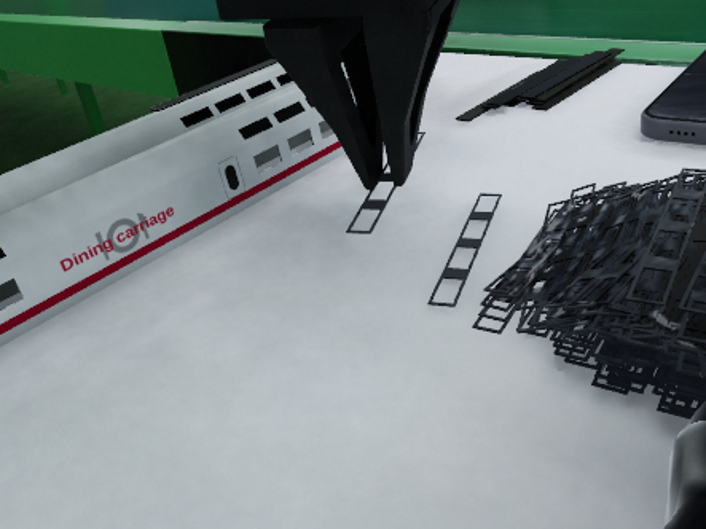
Operator: How distant is the white train car shell @ column 85, row 217 from the black window strip @ column 383, row 203?
A) 22.6 centimetres
B) 11.5 centimetres
C) 44.4 centimetres
Robot: B
Operator: the depth at the surface at column 592, row 153?
A) 12.5 centimetres
B) 32.8 centimetres
C) 20.2 centimetres
Robot: B
Operator: Compute the depth of the white train car shell @ column 85, row 217 in camera coordinates.
A) 12.9 centimetres
B) 2.9 centimetres
C) 27.2 centimetres
D) 6.1 centimetres
Robot: C
Operator: What's the distance between the surface at column 692, row 491 and the surface at column 23, row 376?
A) 10.2 centimetres
B) 21.1 centimetres
C) 43.6 centimetres
Robot: B
